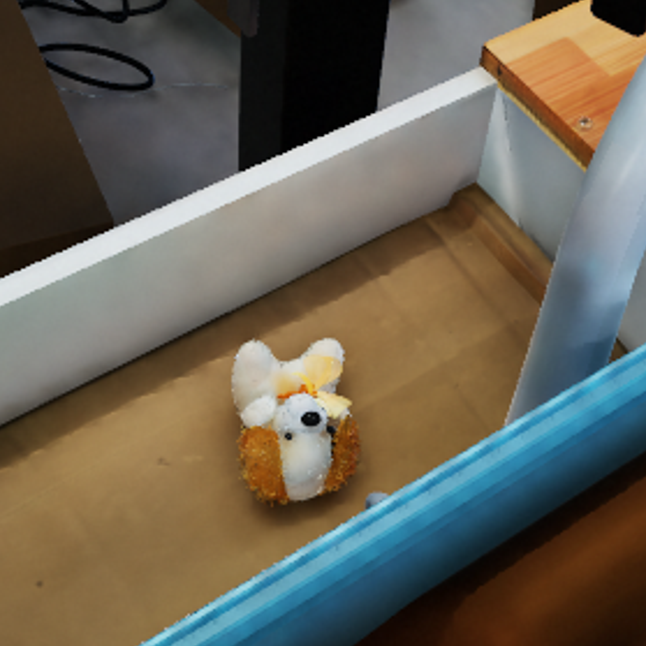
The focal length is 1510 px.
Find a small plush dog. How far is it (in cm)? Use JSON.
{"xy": [283, 413], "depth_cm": 59.8}
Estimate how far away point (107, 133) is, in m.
1.36
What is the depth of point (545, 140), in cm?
65.7
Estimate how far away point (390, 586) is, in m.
0.33
